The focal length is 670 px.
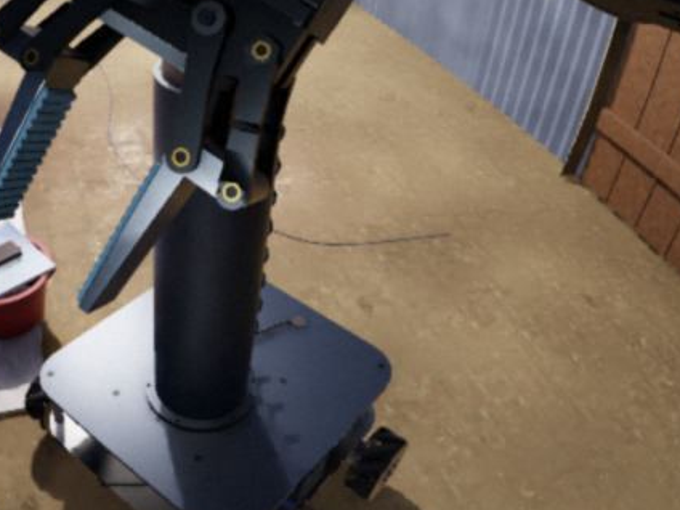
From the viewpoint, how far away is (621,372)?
5.679 ft

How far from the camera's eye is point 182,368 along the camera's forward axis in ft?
3.158

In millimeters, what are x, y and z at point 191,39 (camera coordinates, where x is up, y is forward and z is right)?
(69, 202, -45)

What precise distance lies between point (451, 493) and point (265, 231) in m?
0.793

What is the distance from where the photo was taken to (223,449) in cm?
101.8

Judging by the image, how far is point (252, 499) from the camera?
959 millimetres

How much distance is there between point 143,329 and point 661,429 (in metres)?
1.315

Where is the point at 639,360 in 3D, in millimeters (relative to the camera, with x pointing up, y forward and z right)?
(-288, 1784, 861)

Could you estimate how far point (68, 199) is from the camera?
1890 mm

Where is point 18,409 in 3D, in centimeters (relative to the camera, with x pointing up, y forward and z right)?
(-33.3, 128.4, -67.5)

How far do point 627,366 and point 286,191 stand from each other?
1.154 metres

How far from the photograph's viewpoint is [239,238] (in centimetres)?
82.5

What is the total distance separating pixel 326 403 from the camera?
1131 millimetres

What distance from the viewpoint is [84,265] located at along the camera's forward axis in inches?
66.24

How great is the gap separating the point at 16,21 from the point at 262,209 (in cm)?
62.1

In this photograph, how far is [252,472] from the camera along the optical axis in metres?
0.996
